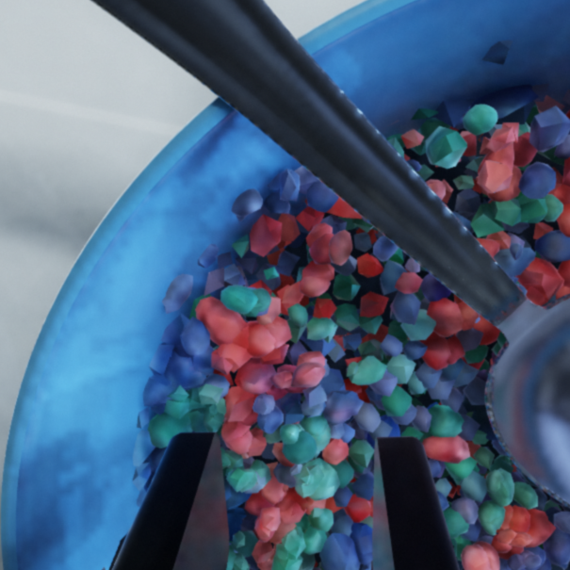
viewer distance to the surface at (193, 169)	0.081 m
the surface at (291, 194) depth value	0.097 m
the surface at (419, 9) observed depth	0.073 m
